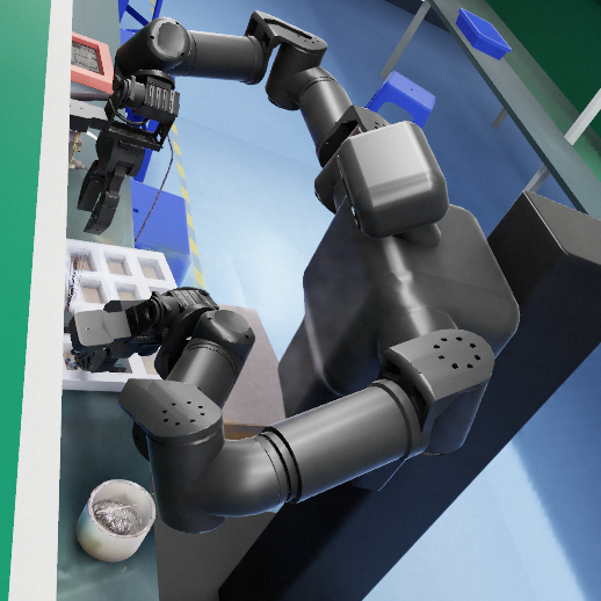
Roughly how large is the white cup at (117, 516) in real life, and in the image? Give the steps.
Physical size ≈ 10.6 cm
Endpoints: (97, 558), (135, 482)
Size in the image = √((135 − 97)² + (558 − 482)²) = 85 px
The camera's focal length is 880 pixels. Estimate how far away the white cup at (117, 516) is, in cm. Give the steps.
Depth = focal length × physical size ÷ size in the image = 880 × 10.6 ÷ 85 = 109.7 cm
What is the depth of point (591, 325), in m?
1.236
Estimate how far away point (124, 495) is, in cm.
120.1
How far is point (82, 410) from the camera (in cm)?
133.5
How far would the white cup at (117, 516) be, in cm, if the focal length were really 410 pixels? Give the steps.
Depth = focal length × physical size ÷ size in the image = 410 × 10.6 ÷ 85 = 51.1 cm
